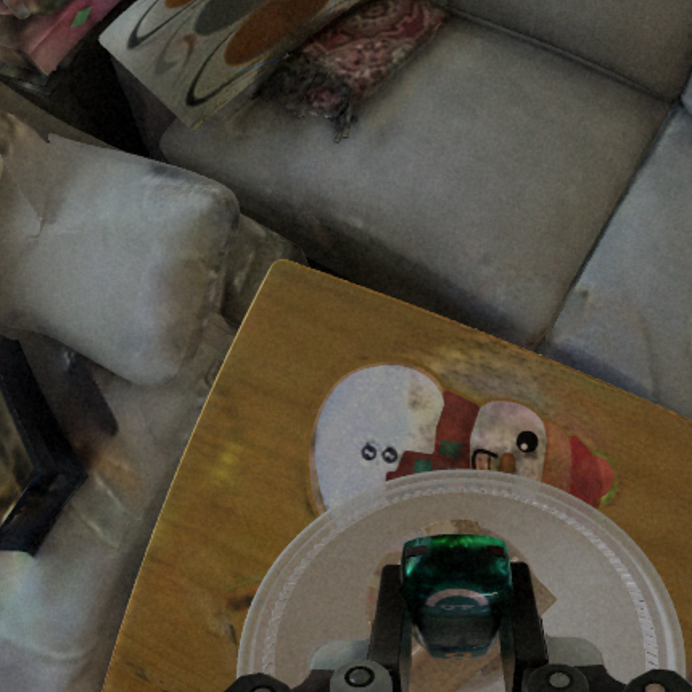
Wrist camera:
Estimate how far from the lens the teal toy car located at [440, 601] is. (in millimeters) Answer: 117 mm
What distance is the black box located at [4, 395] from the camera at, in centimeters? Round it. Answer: 90 cm
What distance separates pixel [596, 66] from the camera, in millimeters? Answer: 946 mm
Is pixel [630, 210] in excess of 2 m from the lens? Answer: no
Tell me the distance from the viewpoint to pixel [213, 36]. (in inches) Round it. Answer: 35 in
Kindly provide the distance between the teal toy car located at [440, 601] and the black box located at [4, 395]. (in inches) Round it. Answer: 39 in
